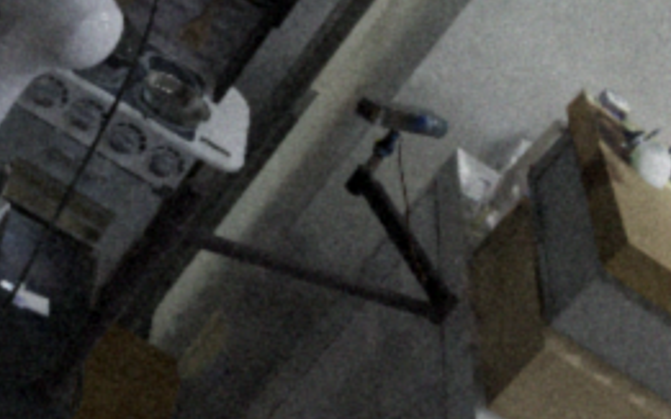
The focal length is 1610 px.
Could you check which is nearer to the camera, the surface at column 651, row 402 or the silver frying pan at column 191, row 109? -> surface at column 651, row 402
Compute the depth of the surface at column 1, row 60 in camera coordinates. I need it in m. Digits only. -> 1.89
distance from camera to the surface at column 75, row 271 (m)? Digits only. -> 2.25
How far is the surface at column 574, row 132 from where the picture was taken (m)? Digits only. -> 2.27
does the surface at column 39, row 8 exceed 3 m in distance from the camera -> Nope.
